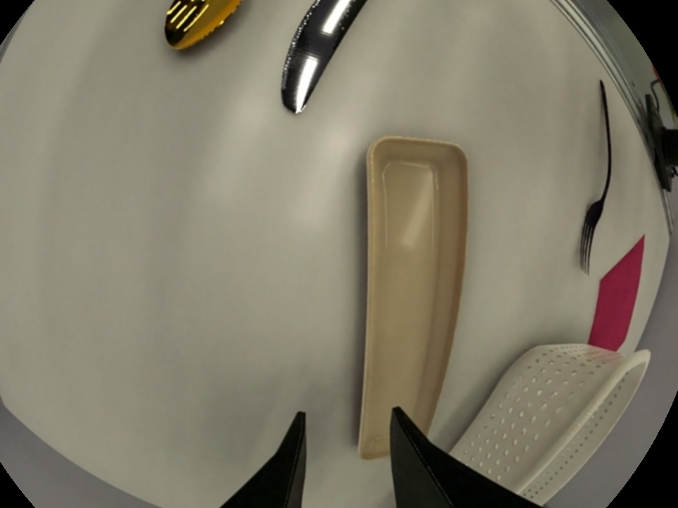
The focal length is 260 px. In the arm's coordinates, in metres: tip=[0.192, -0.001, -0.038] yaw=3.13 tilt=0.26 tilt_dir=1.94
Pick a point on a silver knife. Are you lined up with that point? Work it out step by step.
Silver knife: at (331, 31)
Spot straight below the gripper: (331, 365)
Error right in the picture ≈ -0.001 m
Error up in the picture ≈ 0.180 m
Picture right, in the arm's axes = (cos(yaw), sin(yaw)) = (cos(3.13), sin(3.13)) = (-1.000, 0.012)
Picture up, in the arm's axes = (-sin(yaw), cos(yaw)) = (-0.012, -1.000)
Move = error right × picture right + error up × picture up = -0.001 × (-1.000, 0.012) + 0.180 × (-0.012, -1.000) = (-0.001, -0.180) m
New position = tip + move = (0.192, -0.001) + (-0.001, -0.180) = (0.191, -0.181) m
Length of the move = √((-0.001)² + (-0.180)²) = 0.180 m
Lined up (within 0.02 m)? 0.180 ≥ 0.02, so no
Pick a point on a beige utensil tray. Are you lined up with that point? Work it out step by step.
Beige utensil tray: at (418, 343)
Spot straight below the gripper: (331, 365)
Error right in the picture ≈ 0.051 m
Error up in the picture ≈ 0.010 m
Picture right, in the arm's axes = (cos(yaw), sin(yaw)) = (cos(3.13), sin(3.13)) = (-1.000, 0.012)
Picture up, in the arm's axes = (-sin(yaw), cos(yaw)) = (-0.012, -1.000)
Move = error right × picture right + error up × picture up = 0.051 × (-1.000, 0.012) + 0.010 × (-0.012, -1.000) = (-0.051, -0.009) m
New position = tip + move = (0.192, -0.001) + (-0.051, -0.009) = (0.141, -0.010) m
Length of the move = √((-0.051)² + (-0.009)²) = 0.052 m
Lined up (within 0.02 m)? 0.052 ≥ 0.02, so no
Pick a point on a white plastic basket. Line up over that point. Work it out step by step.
White plastic basket: at (527, 453)
Spot straight below the gripper: (331, 365)
Error right in the picture ≈ 0.119 m
Error up in the picture ≈ -0.054 m
Picture right, in the arm's axes = (cos(yaw), sin(yaw)) = (cos(3.13), sin(3.13)) = (-1.000, 0.012)
Picture up, in the arm's axes = (-sin(yaw), cos(yaw)) = (-0.012, -1.000)
Move = error right × picture right + error up × picture up = 0.119 × (-1.000, 0.012) + (-0.054) × (-0.012, -1.000) = (-0.118, 0.055) m
New position = tip + move = (0.192, -0.001) + (-0.118, 0.055) = (0.074, 0.054) m
Length of the move = √((-0.118)² + 0.055²) = 0.130 m
Lined up to begin with (within 0.02 m)? 0.130 ≥ 0.02, so no
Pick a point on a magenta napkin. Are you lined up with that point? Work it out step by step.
Magenta napkin: at (611, 287)
Spot straight below the gripper: (331, 365)
Error right in the picture ≈ 0.335 m
Error up in the picture ≈ 0.017 m
Picture right, in the arm's axes = (cos(yaw), sin(yaw)) = (cos(3.13), sin(3.13)) = (-1.000, 0.012)
Picture up, in the arm's axes = (-sin(yaw), cos(yaw)) = (-0.012, -1.000)
Move = error right × picture right + error up × picture up = 0.335 × (-1.000, 0.012) + 0.017 × (-0.012, -1.000) = (-0.335, -0.013) m
New position = tip + move = (0.192, -0.001) + (-0.335, -0.013) = (-0.143, -0.014) m
Length of the move = √((-0.335)² + (-0.013)²) = 0.335 m
Lined up (within 0.02 m)? 0.335 ≥ 0.02, so no
